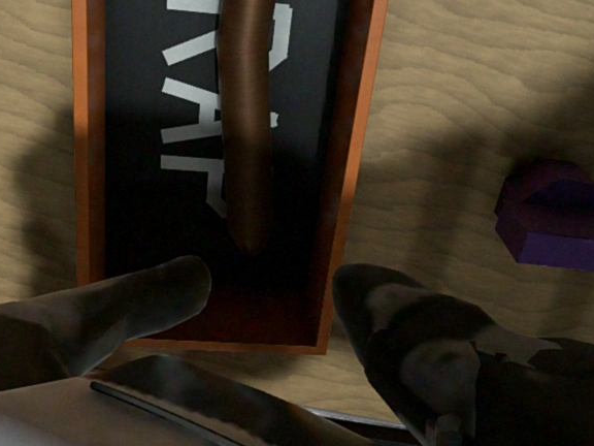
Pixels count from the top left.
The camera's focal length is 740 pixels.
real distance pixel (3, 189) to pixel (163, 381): 145 millimetres.
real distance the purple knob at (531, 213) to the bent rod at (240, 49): 83 millimetres.
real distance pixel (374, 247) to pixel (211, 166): 53 millimetres.
